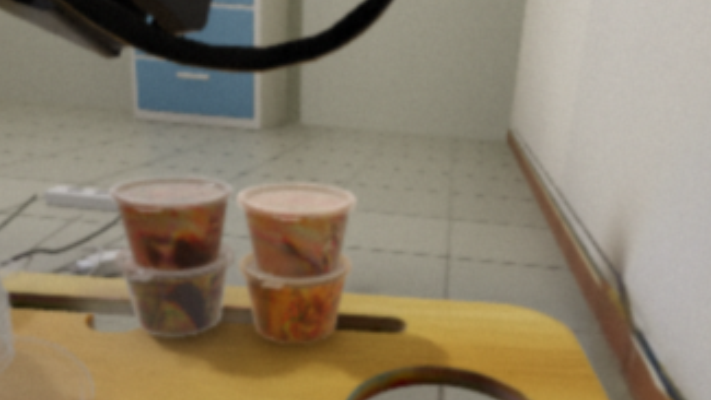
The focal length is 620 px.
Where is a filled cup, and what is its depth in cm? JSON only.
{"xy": [171, 213], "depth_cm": 26.4}
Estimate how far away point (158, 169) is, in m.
1.76
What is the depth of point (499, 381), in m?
0.27
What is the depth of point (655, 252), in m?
0.71
